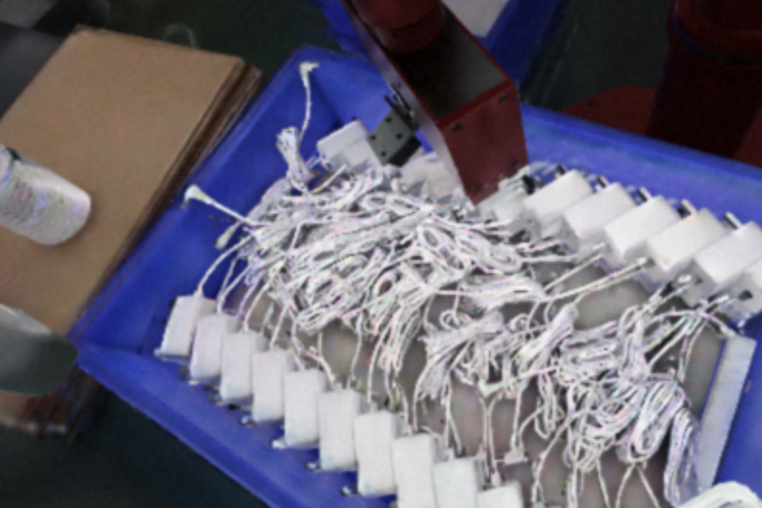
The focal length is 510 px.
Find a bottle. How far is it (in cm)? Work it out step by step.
Location: (24, 185)
Opposite edges: (3, 225), (35, 161)
Size in the image = √((35 - 3)² + (225 - 161)²) = 72 px
Physical size ≈ 6.5 cm
Depth = focal length · physical size / size in the image = 510 · 6.5 / 72 = 46.0 cm
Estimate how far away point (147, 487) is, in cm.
44.7
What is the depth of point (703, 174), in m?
0.375
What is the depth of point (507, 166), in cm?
29.6
